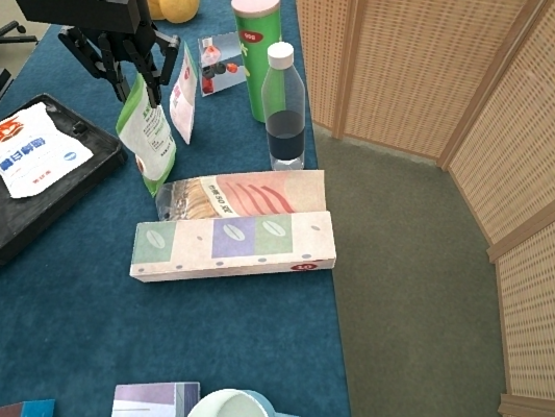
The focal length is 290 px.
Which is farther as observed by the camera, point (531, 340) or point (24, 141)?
point (531, 340)

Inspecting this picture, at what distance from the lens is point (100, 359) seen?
1.265 ft

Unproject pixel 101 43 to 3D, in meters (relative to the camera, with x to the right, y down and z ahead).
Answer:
(-0.200, -0.188, 0.335)

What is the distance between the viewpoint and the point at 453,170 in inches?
51.90

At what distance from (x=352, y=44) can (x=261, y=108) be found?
0.768m

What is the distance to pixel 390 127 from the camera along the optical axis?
1.350 m

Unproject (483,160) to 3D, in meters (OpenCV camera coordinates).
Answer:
(0.788, -0.185, 1.124)

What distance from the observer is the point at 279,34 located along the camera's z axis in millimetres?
456

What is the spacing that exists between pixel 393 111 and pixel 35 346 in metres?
1.352

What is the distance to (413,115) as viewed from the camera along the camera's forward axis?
49.24 inches

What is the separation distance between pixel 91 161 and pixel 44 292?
246 millimetres

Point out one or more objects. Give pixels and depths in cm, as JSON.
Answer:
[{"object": "clear plastic bottle", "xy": [280, 140], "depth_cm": 42.8}, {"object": "white sugar bag", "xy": [27, 132], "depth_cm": 55.5}]

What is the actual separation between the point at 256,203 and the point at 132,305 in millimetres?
228

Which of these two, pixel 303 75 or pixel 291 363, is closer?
pixel 291 363

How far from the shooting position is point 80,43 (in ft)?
1.137

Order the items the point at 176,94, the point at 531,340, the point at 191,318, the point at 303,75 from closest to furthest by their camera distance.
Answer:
1. the point at 191,318
2. the point at 176,94
3. the point at 303,75
4. the point at 531,340

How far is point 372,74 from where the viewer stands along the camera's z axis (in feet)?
3.889

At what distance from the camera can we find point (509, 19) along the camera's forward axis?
2.858 feet
